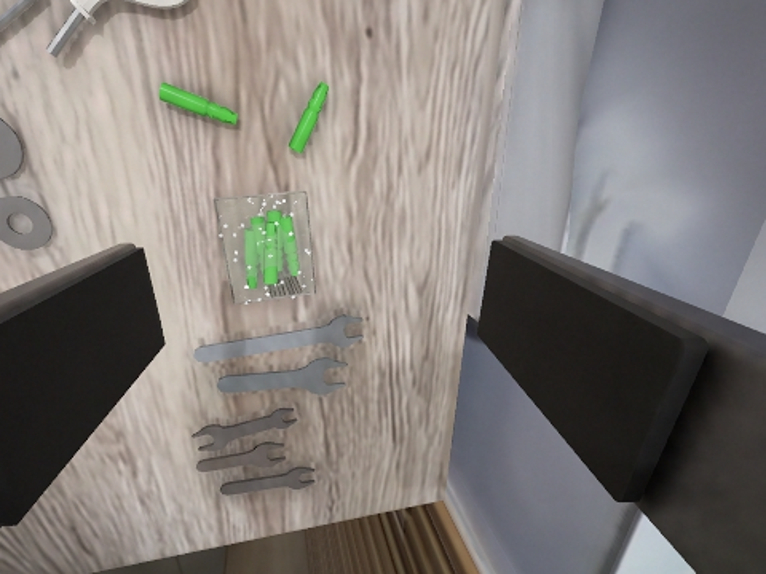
Is the separation between the grey washer seen at (34, 212) and the tool tip below 180 millimetres? (yes/no) -> yes
What three-part shift, in the hand's frame, reaches the surface at (493, 208)? -> Go 84 millimetres to the right, 10 millimetres up and 82 millimetres forward.
Where does the flat wrench seen at (276, 381) sit relative to the end effector, in its frame, along all three axes? -> 27 millimetres to the left, 82 millimetres down and 71 millimetres forward in the gripper frame.
to point at the surface at (232, 380) how must the gripper move in left right and up down -> It needs 50 millimetres to the left and 78 millimetres down.
The surface at (222, 110): how far in front of the fingers, along the direction the hand points? -> About 65 millimetres.
